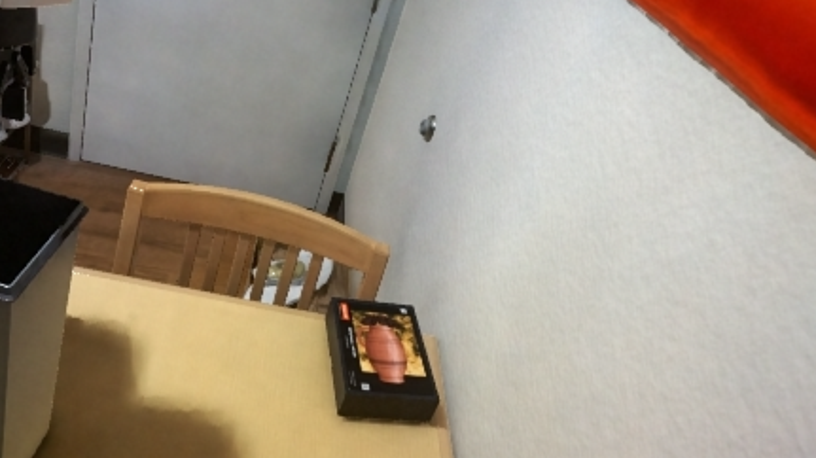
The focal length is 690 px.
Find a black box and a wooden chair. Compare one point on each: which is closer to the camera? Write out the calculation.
Black box: pixel (373, 362), depth ≈ 104.3 cm
Wooden chair: pixel (354, 246), depth ≈ 121.9 cm
Depths: 104.3 < 121.9
Closer to the camera: black box
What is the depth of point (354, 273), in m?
2.15
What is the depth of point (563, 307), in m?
0.81
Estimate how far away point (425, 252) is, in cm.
143.7
